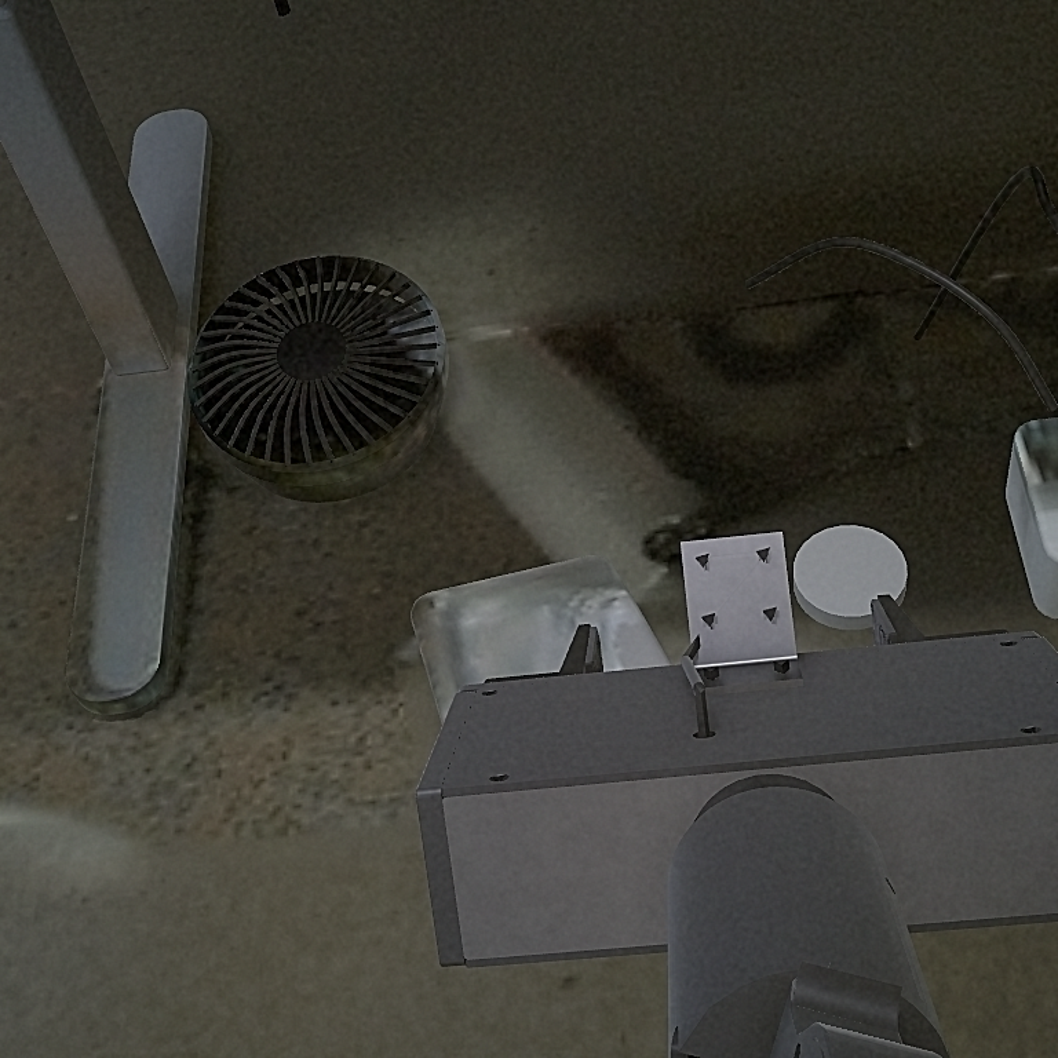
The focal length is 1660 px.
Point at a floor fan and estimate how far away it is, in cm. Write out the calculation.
Position in the image: (289, 369)
Endpoints: (206, 437), (440, 321)
Apparent span = √((440 − 206)² + (437 − 321)²) = 261 px
Actual span ≈ 20.6 cm
Depth = focal length × actual span ÷ apparent span = 1660 × 20.6 ÷ 261 = 131.0 cm
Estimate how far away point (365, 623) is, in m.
1.247
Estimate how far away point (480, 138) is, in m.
1.567
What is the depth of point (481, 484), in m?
1.313
